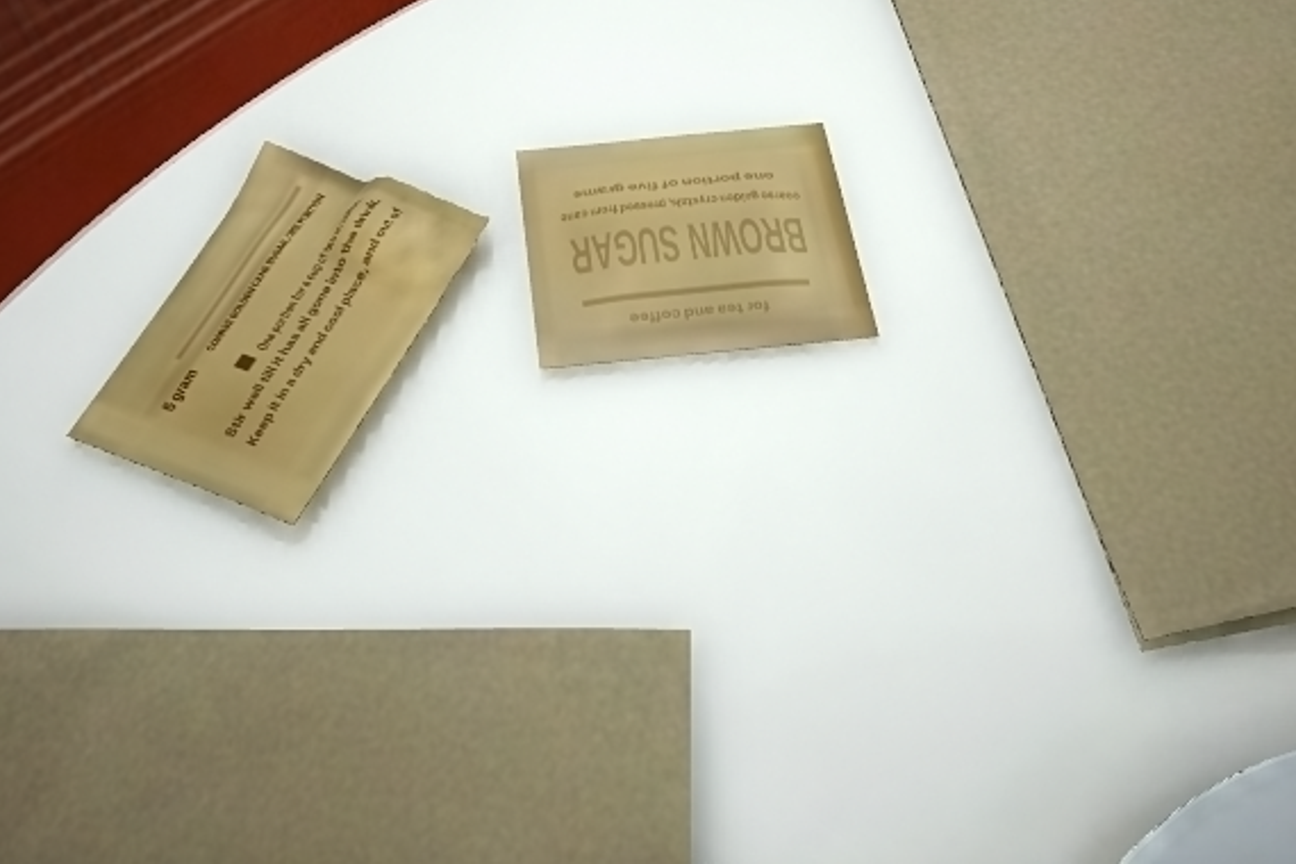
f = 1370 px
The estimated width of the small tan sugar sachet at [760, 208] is 61mm.
